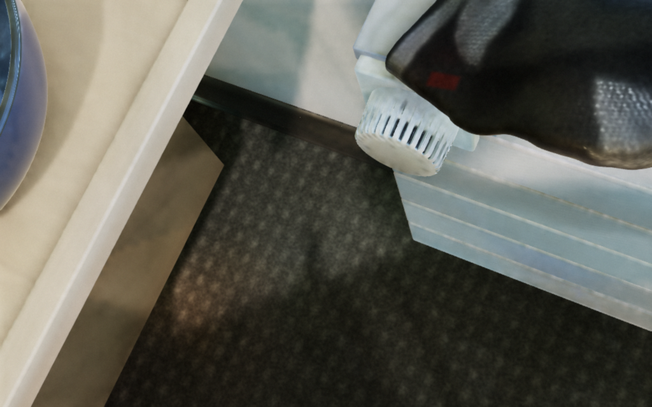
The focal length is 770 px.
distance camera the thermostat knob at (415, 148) 47.4 cm
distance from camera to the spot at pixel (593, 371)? 97.4 cm
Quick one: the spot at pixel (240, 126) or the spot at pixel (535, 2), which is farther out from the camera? The spot at pixel (240, 126)
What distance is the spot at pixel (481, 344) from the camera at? 100.9 cm
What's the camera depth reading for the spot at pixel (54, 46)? 41.7 cm
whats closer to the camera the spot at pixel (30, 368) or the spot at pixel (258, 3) The spot at pixel (30, 368)
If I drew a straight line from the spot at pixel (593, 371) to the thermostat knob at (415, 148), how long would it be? 62.6 cm
